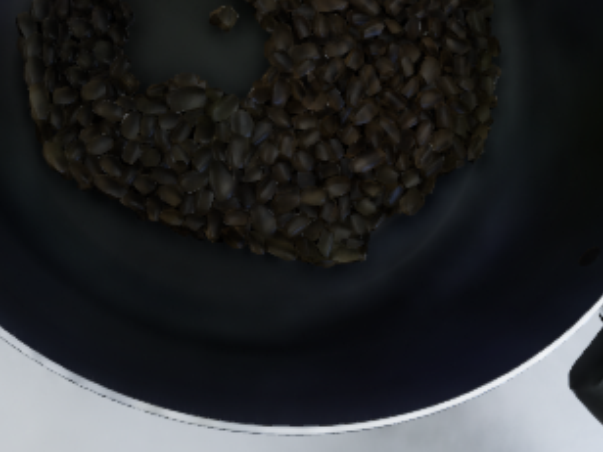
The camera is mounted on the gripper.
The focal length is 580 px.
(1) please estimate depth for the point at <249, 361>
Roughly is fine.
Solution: 7 in.
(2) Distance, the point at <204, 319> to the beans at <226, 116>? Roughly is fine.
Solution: 3 in.
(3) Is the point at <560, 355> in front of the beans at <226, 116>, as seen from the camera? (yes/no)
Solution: No.
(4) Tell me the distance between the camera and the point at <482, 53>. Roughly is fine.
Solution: 9 in.
